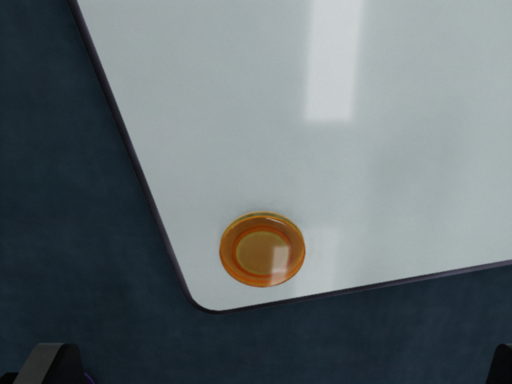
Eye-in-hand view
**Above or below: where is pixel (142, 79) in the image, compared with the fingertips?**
Above

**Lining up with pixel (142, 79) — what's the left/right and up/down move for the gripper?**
Left 4.0 cm and up 4.7 cm

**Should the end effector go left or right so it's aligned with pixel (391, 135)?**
Right

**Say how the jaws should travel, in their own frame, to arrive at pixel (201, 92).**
Left 2.3 cm, up 4.4 cm and forward 6.0 cm

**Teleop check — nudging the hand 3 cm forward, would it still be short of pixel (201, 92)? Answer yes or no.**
Yes

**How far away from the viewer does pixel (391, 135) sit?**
~14.5 cm

